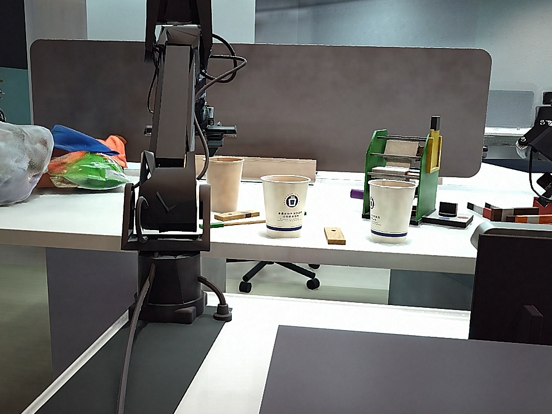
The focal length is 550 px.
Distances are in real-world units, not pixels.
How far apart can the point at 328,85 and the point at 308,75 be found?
0.183 ft

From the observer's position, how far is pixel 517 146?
0.929 meters

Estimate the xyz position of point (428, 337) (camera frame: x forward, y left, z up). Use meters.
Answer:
(0.374, -0.103, -0.088)

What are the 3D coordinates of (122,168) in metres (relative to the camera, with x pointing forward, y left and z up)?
(1.465, 0.408, 0.104)

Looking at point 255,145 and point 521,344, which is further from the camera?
point 255,145

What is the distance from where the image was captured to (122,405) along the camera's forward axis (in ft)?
1.173

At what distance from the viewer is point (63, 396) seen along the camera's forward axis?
0.373 meters

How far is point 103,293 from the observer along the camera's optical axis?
1.495 metres

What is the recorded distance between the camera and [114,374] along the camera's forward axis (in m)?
0.404

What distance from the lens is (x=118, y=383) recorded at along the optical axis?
0.393 metres

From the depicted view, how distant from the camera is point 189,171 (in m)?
0.522

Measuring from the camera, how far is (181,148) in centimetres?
54.9

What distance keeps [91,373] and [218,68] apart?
112.9cm

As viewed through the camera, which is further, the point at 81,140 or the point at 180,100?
the point at 81,140

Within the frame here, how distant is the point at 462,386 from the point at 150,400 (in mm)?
201

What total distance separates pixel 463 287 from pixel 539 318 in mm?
1062

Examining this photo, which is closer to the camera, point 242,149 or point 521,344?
point 521,344

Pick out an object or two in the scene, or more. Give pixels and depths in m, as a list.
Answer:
- white paper cup [277, 195]: 0.805 m
- chair [244, 285]: 2.719 m
- green rack [392, 164]: 1.003 m
- green packet [86, 173]: 1.121 m
